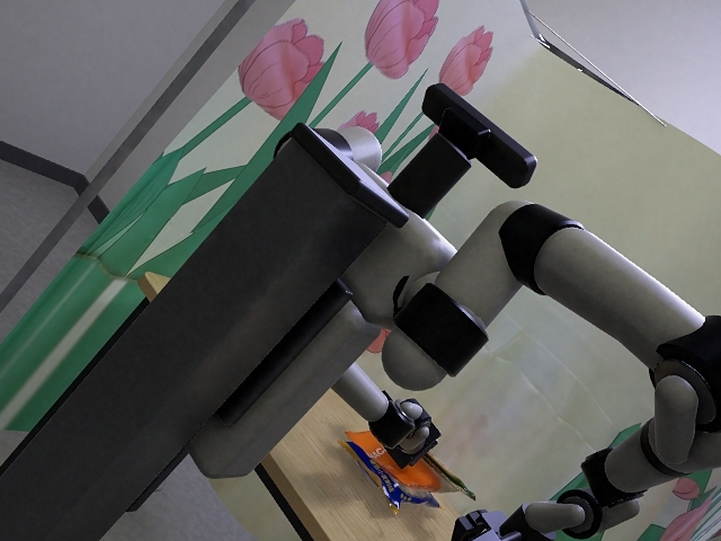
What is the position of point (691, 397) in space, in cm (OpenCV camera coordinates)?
(27.9, 10.7, 56.8)

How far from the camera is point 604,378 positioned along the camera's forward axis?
150.8cm

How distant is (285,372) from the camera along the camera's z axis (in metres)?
0.807

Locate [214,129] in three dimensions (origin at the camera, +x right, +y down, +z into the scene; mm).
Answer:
(-274, -266, 1282)

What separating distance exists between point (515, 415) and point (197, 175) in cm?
91.7

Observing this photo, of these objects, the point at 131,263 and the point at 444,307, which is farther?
the point at 131,263

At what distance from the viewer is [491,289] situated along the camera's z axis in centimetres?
73.9

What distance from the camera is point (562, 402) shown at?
5.088 ft

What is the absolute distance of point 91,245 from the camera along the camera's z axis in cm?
131.7

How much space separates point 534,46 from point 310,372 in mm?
1303

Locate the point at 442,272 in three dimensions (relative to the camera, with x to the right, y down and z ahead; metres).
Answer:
(0.093, 0.002, 0.769)

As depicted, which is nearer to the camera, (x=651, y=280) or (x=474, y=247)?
(x=651, y=280)

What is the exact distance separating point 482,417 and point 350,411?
1.045 feet

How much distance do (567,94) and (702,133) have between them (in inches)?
33.33

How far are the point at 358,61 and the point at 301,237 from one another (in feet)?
2.589

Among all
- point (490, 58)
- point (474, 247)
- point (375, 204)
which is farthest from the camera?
point (490, 58)

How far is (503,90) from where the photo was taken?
1793mm

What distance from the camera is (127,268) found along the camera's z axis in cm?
142.3

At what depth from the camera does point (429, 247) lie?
77.3 centimetres

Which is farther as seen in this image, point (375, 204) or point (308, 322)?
point (308, 322)

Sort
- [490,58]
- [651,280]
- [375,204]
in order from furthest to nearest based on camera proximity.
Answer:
[490,58] → [375,204] → [651,280]

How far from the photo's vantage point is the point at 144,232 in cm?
137.1

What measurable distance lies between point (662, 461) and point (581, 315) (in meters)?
0.164
